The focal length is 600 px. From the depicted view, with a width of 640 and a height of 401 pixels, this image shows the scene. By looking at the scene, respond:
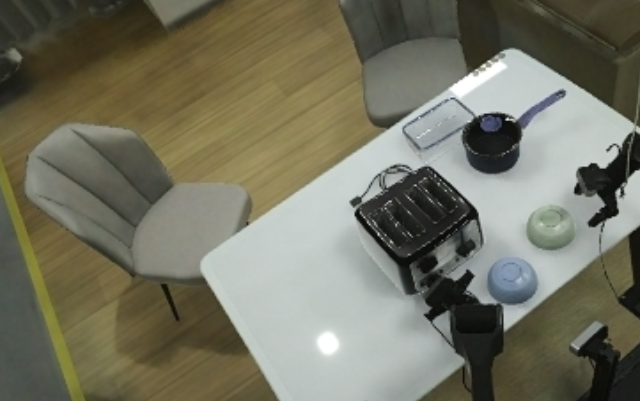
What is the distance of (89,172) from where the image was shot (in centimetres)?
228.7

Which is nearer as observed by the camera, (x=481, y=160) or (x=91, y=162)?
(x=481, y=160)

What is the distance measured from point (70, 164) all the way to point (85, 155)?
2.52 inches

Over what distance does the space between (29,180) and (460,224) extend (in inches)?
57.67

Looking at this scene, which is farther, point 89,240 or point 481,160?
point 89,240

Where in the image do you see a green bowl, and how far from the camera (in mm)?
(541,229), 1520 mm

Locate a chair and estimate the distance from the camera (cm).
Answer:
(398, 2), 253.7 cm

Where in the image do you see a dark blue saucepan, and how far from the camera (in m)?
(506, 164), 1.690 m

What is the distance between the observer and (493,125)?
168.1 cm

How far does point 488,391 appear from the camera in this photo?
3.587 ft

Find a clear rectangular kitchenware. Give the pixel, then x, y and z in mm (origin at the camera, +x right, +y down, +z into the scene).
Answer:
(456,117), at (410, -245, 1801)

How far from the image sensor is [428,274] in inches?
60.15

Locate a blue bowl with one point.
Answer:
(520, 286)

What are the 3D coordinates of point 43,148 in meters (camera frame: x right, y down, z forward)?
(-0.950, -0.175, 2.191)

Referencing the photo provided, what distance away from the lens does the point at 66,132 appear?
88.29 inches

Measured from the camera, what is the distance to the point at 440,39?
101.06 inches

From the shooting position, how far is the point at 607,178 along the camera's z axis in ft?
4.582

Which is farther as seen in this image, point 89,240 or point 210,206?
point 210,206

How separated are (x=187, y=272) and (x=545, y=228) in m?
1.275

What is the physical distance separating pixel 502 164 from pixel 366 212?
1.422 ft

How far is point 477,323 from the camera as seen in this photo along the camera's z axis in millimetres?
1071

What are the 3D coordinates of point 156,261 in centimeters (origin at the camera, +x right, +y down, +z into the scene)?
(-59.7, 22.9, 227.1)
